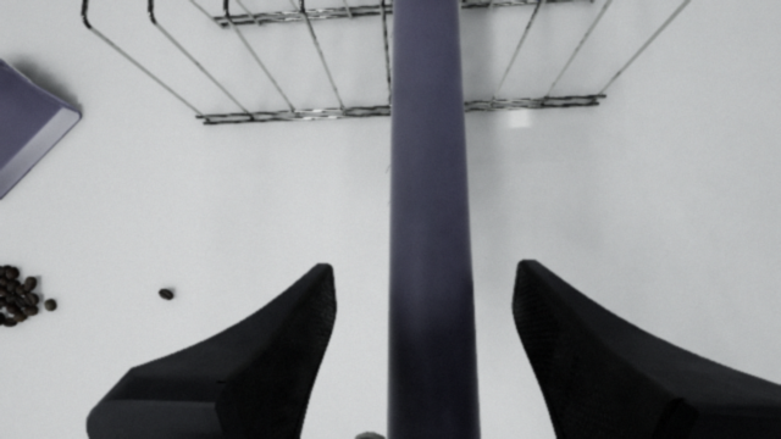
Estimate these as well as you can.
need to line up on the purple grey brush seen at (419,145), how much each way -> Centering the claw on the purple grey brush means moving it 0.1 inches to the left and 1.9 inches up.
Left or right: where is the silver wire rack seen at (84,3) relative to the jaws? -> Measured against the claw, the silver wire rack seen at (84,3) lies left.
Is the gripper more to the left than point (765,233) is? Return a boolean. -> true
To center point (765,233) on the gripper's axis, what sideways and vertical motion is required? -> Aligning the claw with point (765,233) in the gripper's own frame takes 9.5 inches to the right and 1.4 inches down.
